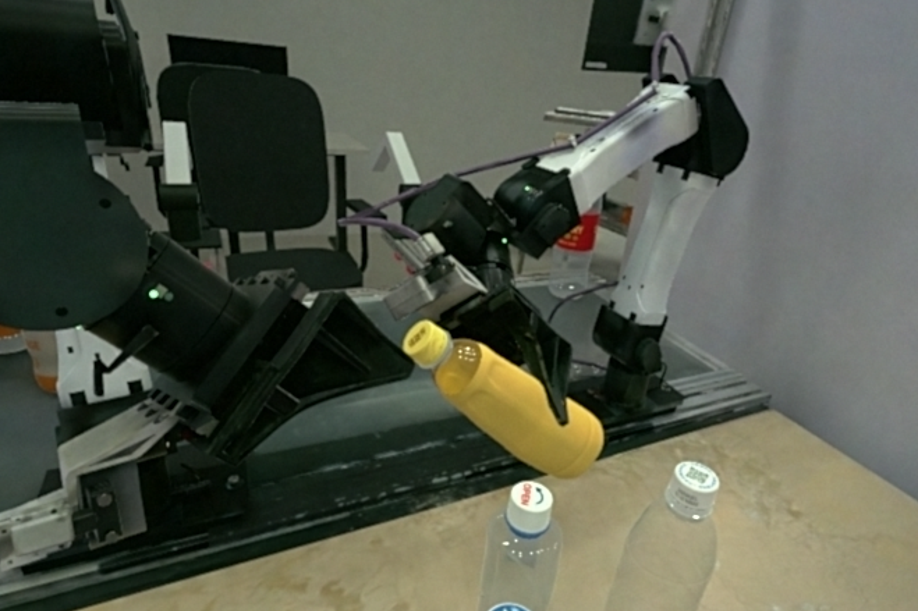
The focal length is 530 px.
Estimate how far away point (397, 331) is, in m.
0.96
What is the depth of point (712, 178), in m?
0.64
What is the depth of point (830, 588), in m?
0.55
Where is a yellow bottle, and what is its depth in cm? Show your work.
Position in the image: (532, 434)
Endpoints: (491, 435), (529, 376)
Size in the image = √((529 − 491)² + (435 − 376)²) = 70 px
Real size ≈ 5.8 cm
Distance = focal length × real size ÷ size in the image = 530 × 5.8 ÷ 70 = 43.9 cm
